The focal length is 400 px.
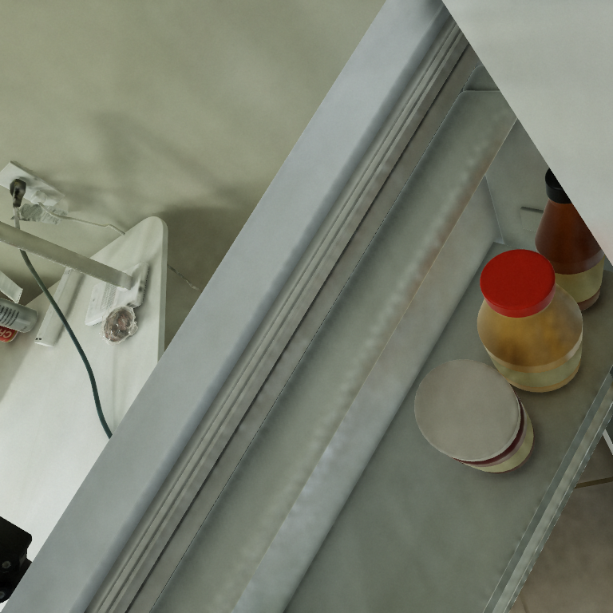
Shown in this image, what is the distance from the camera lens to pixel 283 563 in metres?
0.351

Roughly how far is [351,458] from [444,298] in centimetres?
17.6

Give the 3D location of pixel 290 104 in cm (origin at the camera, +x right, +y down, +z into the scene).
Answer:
(-3.1, -39.8, 78.5)

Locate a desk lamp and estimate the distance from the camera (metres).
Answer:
[126, 294], 0.829 metres

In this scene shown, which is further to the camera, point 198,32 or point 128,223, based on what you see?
point 128,223

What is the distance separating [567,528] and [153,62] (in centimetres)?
127.0

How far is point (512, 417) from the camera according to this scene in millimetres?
239

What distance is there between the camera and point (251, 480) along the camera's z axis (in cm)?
24.1

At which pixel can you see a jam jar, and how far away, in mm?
[455,417], 256 mm

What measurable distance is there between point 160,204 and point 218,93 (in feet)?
1.000

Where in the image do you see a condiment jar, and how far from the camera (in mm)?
(512,287), 234 mm

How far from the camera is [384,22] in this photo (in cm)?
25.8

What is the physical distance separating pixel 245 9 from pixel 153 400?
673 millimetres

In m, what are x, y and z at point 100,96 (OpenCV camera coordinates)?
(-0.370, -0.379, 0.715)

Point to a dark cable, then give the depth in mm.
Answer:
(24, 253), 769 mm

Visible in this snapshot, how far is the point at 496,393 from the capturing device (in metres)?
0.248

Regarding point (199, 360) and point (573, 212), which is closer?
point (199, 360)

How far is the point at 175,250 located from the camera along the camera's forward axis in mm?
1066

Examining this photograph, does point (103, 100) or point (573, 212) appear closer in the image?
point (573, 212)

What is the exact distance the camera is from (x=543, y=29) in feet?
0.325

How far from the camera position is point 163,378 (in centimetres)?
23.5

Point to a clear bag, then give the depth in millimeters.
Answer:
[115,315], 776 millimeters
